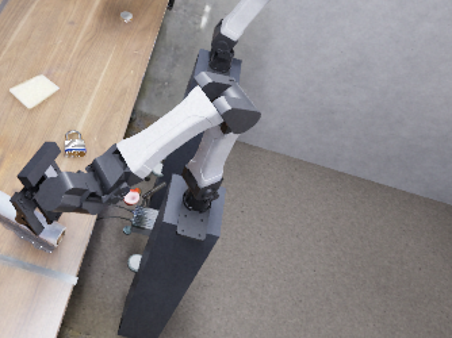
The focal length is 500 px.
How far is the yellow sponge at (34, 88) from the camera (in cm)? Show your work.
Real size ≈ 10.1 cm
Edge pixels: (19, 100), (48, 79)
Apparent size = √((48 - 19)² + (100 - 79)²) = 36 px
Depth = focal length × real size / apparent size = 500 × 10.1 / 36 = 140.3 cm
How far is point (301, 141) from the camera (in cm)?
245.3
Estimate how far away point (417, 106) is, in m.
2.153
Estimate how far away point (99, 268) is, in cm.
197.8
